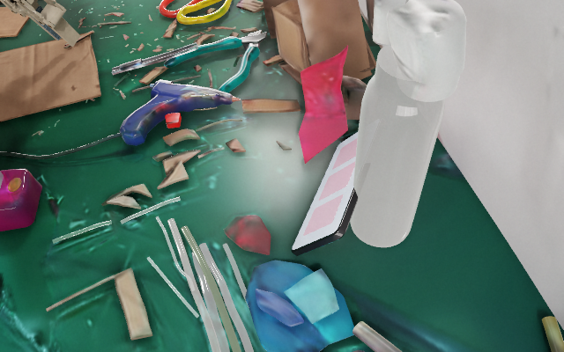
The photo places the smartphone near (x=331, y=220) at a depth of 421 mm.
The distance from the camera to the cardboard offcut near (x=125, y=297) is 427 mm.
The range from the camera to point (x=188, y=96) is 584 mm.
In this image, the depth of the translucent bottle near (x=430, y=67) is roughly 298 mm.
